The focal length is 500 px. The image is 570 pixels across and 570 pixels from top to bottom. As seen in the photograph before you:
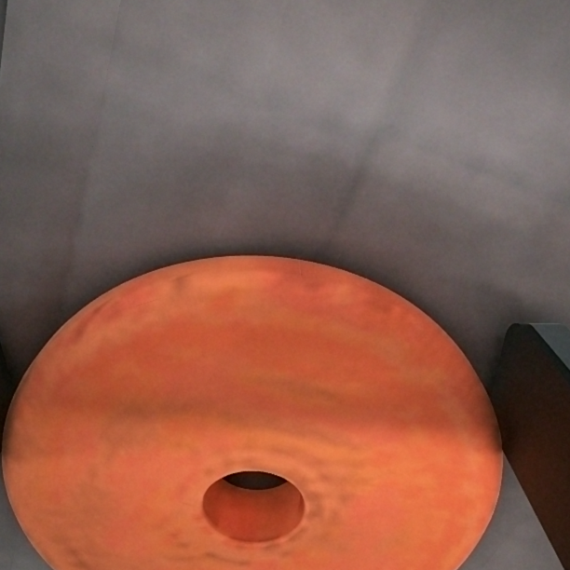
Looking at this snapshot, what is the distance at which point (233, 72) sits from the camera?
68mm

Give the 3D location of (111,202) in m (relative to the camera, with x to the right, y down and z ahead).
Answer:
(-0.026, -0.012, 0.075)

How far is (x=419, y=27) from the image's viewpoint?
0.215ft

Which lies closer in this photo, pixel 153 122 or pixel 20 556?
pixel 153 122

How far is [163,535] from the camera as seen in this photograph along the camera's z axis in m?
0.089

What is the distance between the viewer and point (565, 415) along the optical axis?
0.065 meters

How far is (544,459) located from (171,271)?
59 mm

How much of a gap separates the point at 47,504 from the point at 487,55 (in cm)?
9.7

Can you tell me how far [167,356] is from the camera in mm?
72

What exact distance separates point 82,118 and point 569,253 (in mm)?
76

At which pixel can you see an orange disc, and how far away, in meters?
(204,405), 0.076 meters

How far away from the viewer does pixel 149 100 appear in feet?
0.226

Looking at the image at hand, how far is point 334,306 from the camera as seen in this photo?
6.9cm

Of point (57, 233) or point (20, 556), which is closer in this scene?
point (57, 233)

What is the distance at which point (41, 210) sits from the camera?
74 millimetres

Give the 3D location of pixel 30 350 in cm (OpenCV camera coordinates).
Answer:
(-4.3, 1.1, 8.5)

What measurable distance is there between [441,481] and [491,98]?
60mm

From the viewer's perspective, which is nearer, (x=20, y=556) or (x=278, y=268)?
(x=278, y=268)
